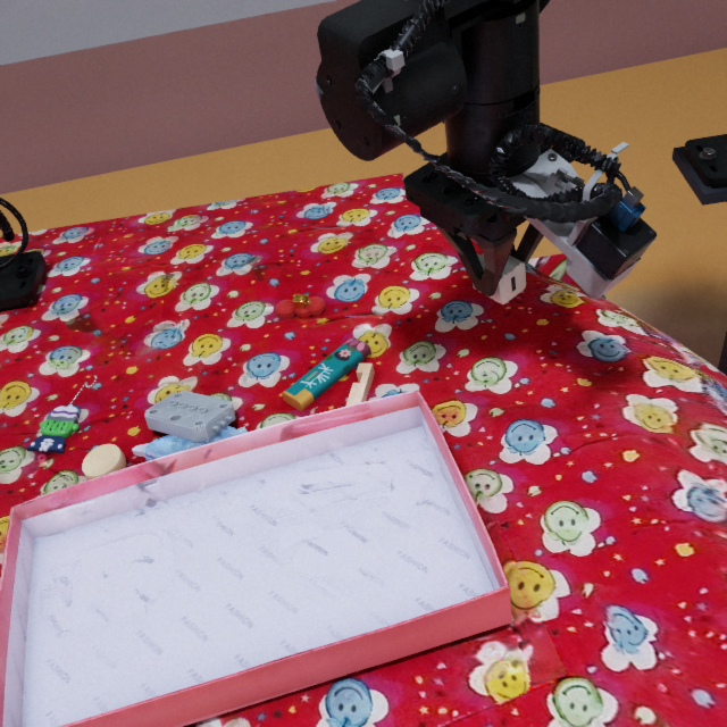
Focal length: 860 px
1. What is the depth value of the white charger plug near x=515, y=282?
600 mm.
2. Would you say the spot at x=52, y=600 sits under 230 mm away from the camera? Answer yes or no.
No.
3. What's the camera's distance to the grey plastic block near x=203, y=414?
630 mm.
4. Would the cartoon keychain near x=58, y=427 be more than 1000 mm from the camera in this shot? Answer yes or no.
No.
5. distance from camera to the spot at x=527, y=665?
478 mm.
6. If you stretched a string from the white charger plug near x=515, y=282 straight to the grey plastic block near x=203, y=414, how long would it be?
244 mm.
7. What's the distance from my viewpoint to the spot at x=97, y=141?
1864 mm.
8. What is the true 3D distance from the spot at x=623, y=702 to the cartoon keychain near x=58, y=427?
446 mm.
